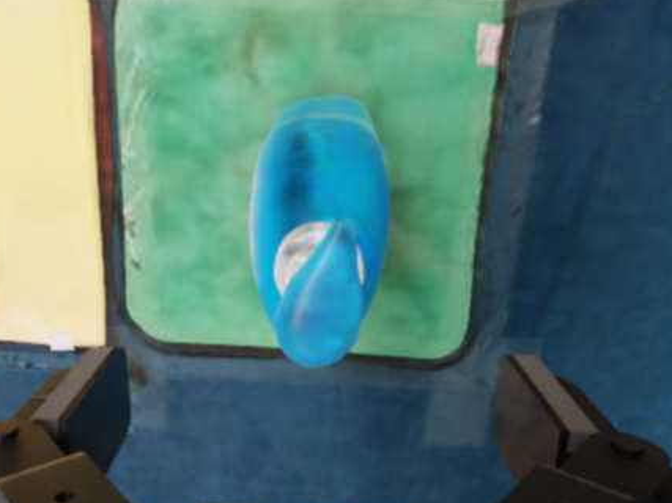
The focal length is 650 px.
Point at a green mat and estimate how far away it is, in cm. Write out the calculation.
Location: (214, 65)
Endpoints: (148, 75), (541, 122)
Apparent size = √((541 - 148)² + (122 - 75)²) = 396 px
True size ≈ 28.7 cm
Distance = focal length · true size / apparent size = 650 · 28.7 / 396 = 47.1 cm
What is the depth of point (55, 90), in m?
0.474
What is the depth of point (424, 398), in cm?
54.2
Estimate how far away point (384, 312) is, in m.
0.515
